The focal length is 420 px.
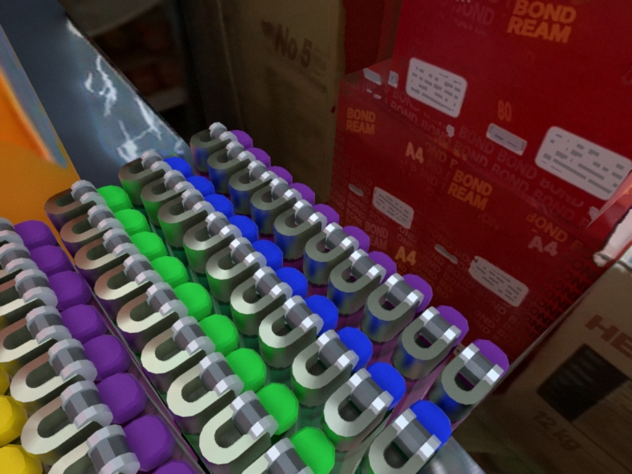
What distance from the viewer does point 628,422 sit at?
589mm

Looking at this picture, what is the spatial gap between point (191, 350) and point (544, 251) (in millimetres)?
611

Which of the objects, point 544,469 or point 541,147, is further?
point 544,469

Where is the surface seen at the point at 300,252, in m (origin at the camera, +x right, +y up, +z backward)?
(-0.004, -0.004, -0.125)

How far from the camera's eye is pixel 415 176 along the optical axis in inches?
28.73

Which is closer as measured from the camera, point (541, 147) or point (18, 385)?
point (18, 385)

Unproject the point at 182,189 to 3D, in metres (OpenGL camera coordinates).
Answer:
(-0.041, 0.014, -0.129)

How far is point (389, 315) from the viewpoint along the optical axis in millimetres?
103

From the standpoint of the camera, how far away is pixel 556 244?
0.572 m

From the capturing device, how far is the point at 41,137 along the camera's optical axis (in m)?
0.126

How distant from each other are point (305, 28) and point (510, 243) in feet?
1.710

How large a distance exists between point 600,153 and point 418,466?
1.719 ft

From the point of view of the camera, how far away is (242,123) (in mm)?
1165

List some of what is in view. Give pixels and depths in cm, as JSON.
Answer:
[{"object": "blue lighter", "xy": [428, 424], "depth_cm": 9.0}, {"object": "purple lighter", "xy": [465, 382], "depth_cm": 10.3}]

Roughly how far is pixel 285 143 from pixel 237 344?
37.76 inches

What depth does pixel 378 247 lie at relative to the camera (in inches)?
37.17

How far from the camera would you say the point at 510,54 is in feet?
1.661

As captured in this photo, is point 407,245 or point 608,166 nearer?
point 608,166
